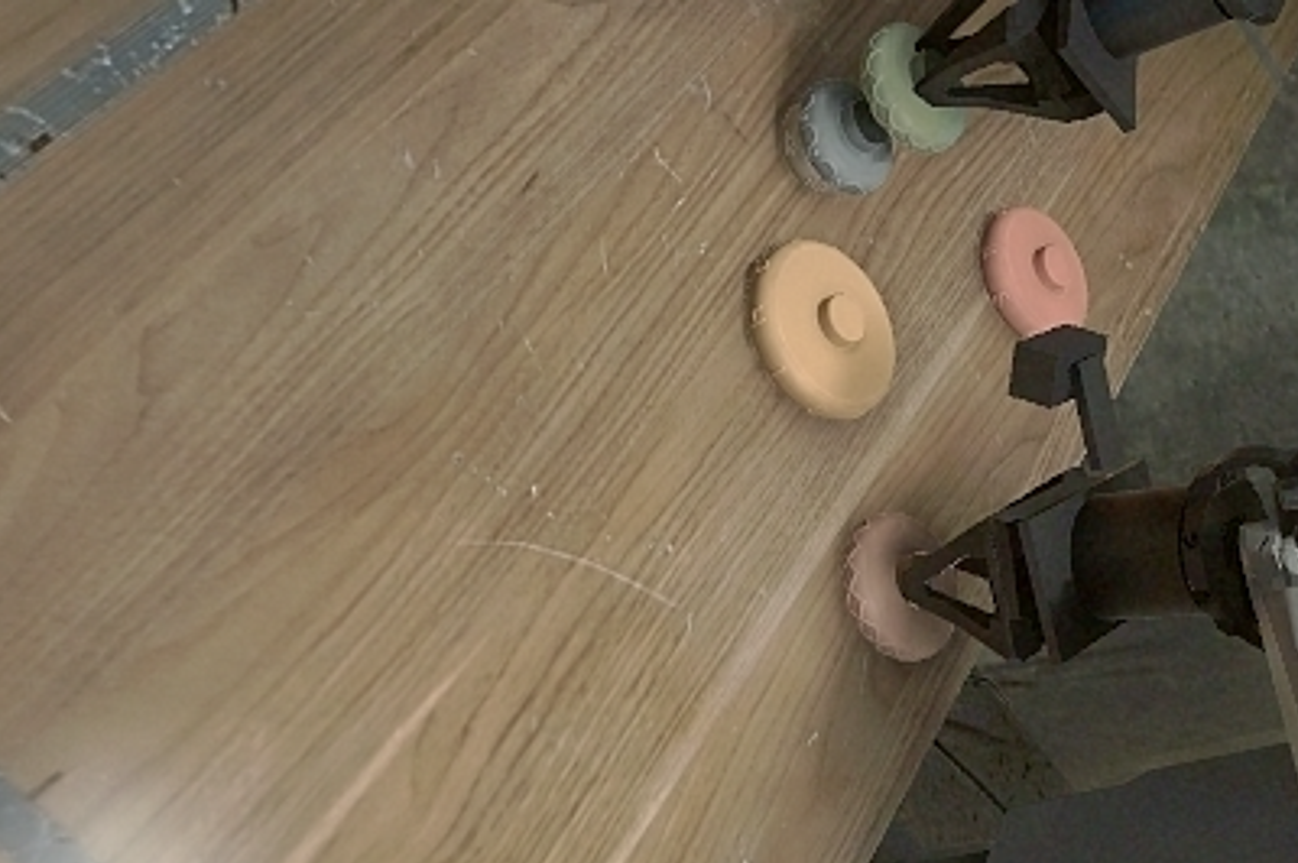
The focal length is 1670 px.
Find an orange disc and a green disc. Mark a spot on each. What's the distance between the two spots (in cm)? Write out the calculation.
Orange disc: at (829, 374), depth ~ 82.6 cm
Green disc: at (939, 124), depth ~ 83.0 cm
Gap across the image ~ 13.6 cm
Depth gap = 83.0 - 82.6 = 0.4 cm
Distance = sqrt(gap across the image**2 + depth gap**2) = sqrt(13.6**2 + 0.4**2) = 13.6 cm
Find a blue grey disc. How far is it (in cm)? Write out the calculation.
Position in the image: (838, 160)
Opposite edges: (811, 84), (873, 187)
Apparent size = sqrt((873 - 811)**2 + (187 - 84)**2) = 120 px
True size ~ 6.0 cm
Depth = focal length * true size / apparent size = 1670 * 6.0 / 120 = 83.5 cm
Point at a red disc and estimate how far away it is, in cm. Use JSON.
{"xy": [1023, 261], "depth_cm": 96.1}
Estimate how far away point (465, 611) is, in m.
0.674
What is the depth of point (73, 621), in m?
0.568
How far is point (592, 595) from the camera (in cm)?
71.9
